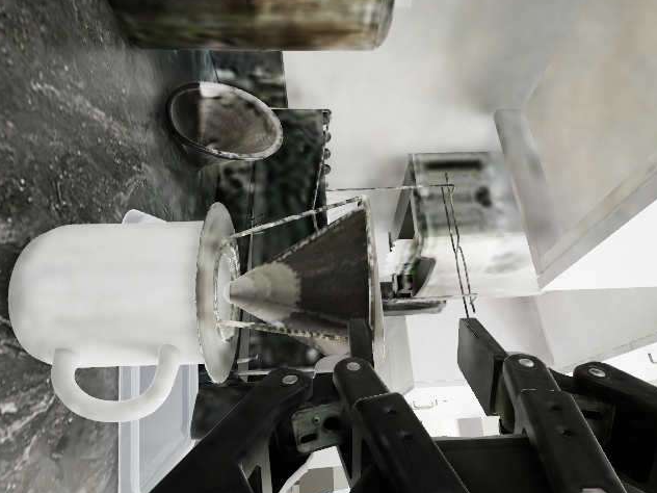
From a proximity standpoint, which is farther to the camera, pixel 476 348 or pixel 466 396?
pixel 466 396

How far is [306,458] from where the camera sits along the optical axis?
4.61 inches

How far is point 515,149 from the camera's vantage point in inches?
26.21

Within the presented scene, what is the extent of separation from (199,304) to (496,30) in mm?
589

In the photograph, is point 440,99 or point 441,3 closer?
point 441,3

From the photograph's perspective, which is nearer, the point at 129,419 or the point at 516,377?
the point at 516,377

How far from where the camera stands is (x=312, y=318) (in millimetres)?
208

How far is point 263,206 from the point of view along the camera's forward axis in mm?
554

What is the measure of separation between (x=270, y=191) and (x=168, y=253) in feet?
1.214

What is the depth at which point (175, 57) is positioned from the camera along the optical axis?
442mm

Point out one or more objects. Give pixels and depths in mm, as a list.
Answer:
- wire stand [222,231]: 237 mm
- white cup [140,287]: 196 mm
- dark tapered container [243,127]: 490 mm

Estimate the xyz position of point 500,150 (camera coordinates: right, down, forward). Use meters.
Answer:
(0.344, -0.191, 0.805)

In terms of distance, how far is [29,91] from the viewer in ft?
0.728

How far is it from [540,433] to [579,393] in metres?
0.040

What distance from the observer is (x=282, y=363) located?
1.503 ft

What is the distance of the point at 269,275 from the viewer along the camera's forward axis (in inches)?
8.76

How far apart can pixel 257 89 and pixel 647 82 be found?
502 millimetres

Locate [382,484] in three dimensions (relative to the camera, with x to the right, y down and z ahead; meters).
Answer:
(0.011, 0.048, 0.081)
